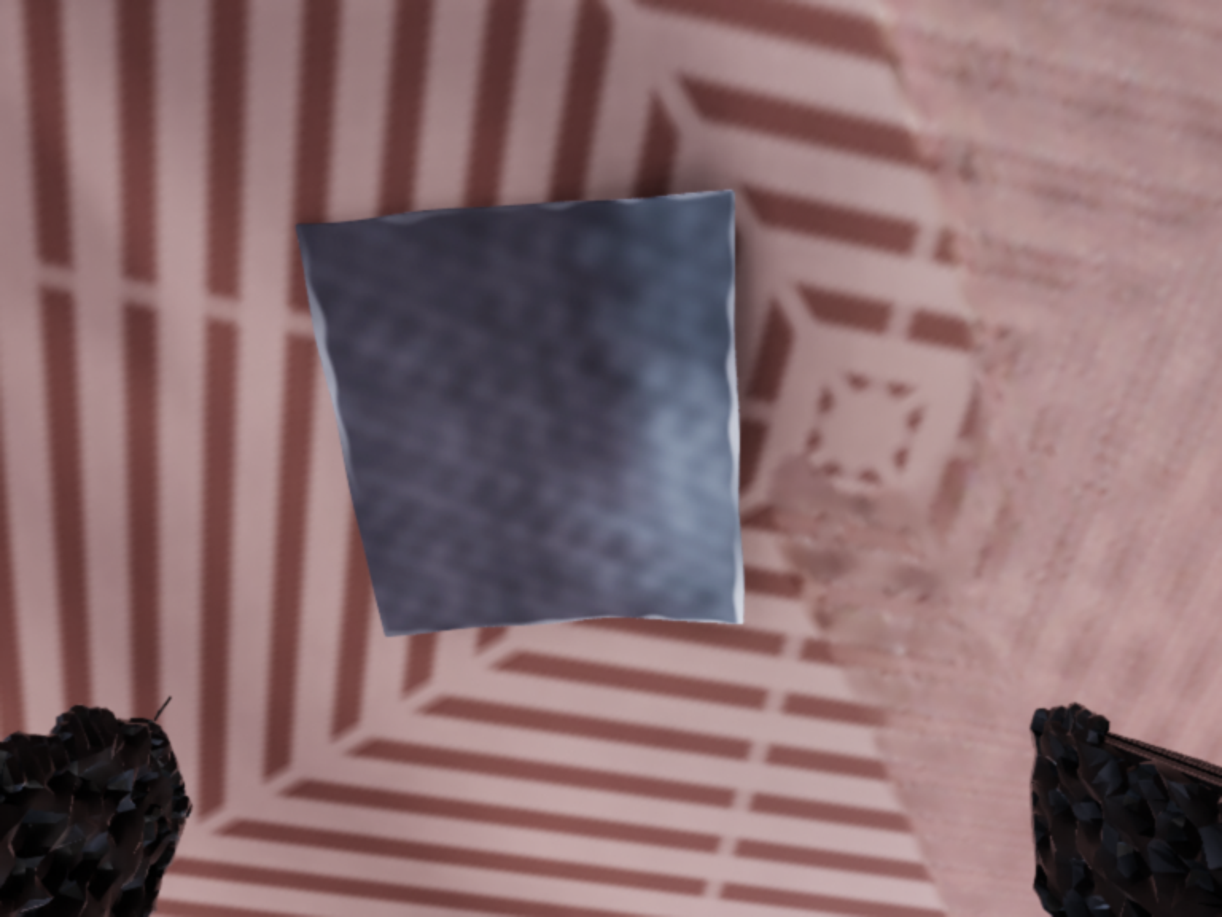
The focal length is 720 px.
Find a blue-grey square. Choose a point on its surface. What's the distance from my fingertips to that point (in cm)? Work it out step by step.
Where the fingertips would meet: pixel (597, 770), depth ≈ 7.8 cm
Blue-grey square: pixel (613, 339), depth ≈ 11.8 cm
Ahead = object depth - fingertip depth = 11.8 - 7.8 = 4.0 cm
Right of the fingertips ≈ 0.2 cm
Down from the fingertips ≈ -5.3 cm
Distance = sqrt(ahead^2 + right^2 + down^2) = sqrt(4.0^2 + 0.2^2 + (-5.3)^2) = 6.6 cm
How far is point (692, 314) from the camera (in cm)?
11.4
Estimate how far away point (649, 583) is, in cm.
13.3
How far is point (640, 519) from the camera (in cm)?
12.8
